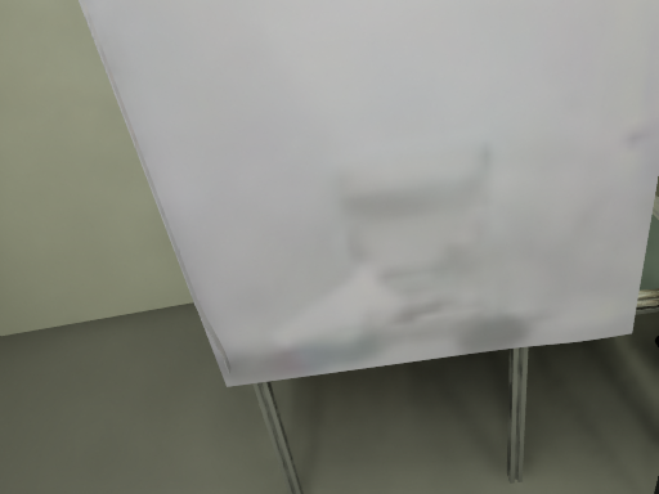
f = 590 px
[request] Estimate how far from the lens the spot at (174, 353) is. In centimeters, please. Format: JSON
[reply] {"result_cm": 266}
[request] Need depth of the spot at (17, 413) from the camera. In centimeters, please. Format: JSON
[reply] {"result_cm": 250}
[request] Estimate depth: the spot at (129, 466). In centimeters, please. Format: JSON
[reply] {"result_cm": 218}
[request] Q: distance between the spot at (129, 466) and the spot at (174, 353) in centimeters? Format: JSON
[reply] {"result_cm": 59}
[request] What's the length of the vector from the spot at (574, 364) to the spot at (17, 413) in centimeters? Format: JSON
[reply] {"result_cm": 230}
[request] How far away from the viewer does the spot at (574, 364) sit in centimeters? Format: JSON
[reply] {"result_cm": 225}
[request] How long would a straight line from the spot at (299, 434) to the spot at (255, 454) be in centimeters? Format: JSON
[reply] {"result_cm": 17}
[request] what depth is the spot at (255, 454) at
In centimeters, please. Format: JSON
[reply] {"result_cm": 213}
